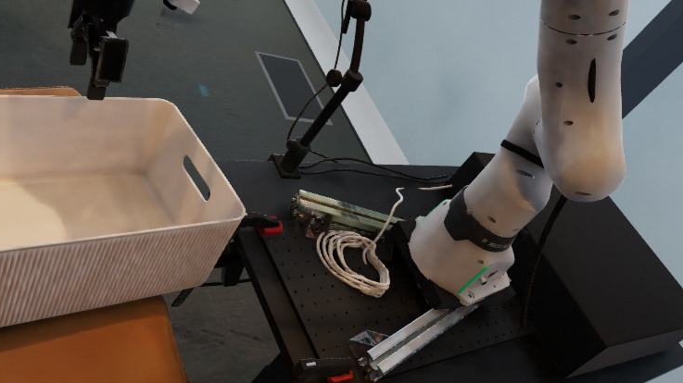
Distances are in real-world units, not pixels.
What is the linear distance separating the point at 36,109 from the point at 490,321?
33.63 inches

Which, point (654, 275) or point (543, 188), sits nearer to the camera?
point (543, 188)

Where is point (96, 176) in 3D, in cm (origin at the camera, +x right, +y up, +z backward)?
(-41.4, 2.7, -111.1)

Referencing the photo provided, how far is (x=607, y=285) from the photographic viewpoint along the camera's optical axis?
131.8 centimetres

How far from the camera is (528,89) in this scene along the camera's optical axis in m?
1.028

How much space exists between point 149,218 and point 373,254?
15.13 inches

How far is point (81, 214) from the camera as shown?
3.407 feet

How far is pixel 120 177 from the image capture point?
1138 millimetres

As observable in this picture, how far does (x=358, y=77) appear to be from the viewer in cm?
108.8

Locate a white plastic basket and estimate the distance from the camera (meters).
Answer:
(25, 229), 0.969 meters

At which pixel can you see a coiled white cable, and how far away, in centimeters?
(383, 269), 115.1 centimeters

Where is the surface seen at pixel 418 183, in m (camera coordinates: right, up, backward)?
(0.170, 0.018, -1.435)

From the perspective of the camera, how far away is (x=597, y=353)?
1186 mm

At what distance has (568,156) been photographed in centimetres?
87.9

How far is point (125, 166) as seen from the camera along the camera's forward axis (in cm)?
114.1

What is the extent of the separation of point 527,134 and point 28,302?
0.733m

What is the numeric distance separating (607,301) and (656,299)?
0.187m

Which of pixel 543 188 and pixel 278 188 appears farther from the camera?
pixel 278 188

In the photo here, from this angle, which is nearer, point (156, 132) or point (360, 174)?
point (156, 132)
